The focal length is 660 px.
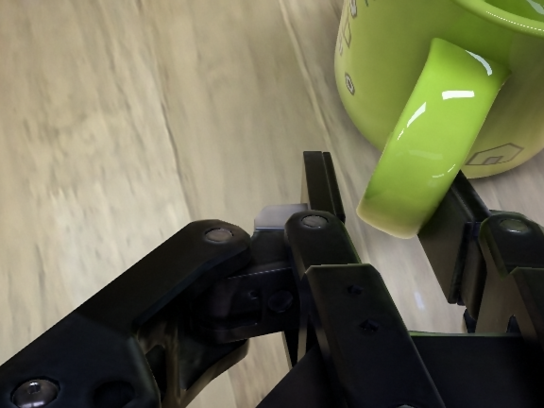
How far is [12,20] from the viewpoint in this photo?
9.53 inches

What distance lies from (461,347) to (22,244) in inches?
6.48

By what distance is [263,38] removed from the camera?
24.0cm

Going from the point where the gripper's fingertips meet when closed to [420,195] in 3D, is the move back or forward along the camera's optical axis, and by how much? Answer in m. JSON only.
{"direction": "back", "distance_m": 0.023}

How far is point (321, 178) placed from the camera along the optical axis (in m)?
0.153

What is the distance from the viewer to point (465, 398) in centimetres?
8.9

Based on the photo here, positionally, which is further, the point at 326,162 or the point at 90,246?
the point at 90,246

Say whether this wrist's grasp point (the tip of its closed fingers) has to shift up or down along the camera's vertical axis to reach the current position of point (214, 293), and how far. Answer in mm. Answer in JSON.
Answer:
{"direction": "down", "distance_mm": 21}

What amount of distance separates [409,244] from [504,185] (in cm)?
3.9

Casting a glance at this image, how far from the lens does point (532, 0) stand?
235mm

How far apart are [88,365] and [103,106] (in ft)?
0.520

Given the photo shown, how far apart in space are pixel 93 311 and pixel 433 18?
0.318ft

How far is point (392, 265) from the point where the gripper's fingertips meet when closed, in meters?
0.052

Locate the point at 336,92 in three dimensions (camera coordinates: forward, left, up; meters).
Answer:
(0.235, -0.023, 0.040)

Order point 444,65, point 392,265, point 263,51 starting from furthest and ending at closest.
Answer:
point 263,51 → point 392,265 → point 444,65

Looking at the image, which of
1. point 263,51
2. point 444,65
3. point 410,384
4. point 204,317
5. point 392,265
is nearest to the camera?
point 410,384

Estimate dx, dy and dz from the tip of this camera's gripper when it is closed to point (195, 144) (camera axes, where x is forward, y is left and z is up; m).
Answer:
(0.054, 0.053, 0.016)

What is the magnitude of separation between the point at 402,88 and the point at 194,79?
0.278 feet

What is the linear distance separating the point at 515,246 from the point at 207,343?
61mm

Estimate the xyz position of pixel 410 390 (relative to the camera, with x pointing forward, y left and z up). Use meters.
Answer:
(0.081, -0.017, -0.023)

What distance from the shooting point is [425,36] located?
154 millimetres

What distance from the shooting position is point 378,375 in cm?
8.3

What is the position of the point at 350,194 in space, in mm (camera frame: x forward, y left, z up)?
(225, -27, 3)

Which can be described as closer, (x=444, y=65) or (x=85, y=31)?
(x=444, y=65)

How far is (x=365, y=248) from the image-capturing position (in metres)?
0.220

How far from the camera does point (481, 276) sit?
0.433ft

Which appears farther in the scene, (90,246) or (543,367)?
(90,246)
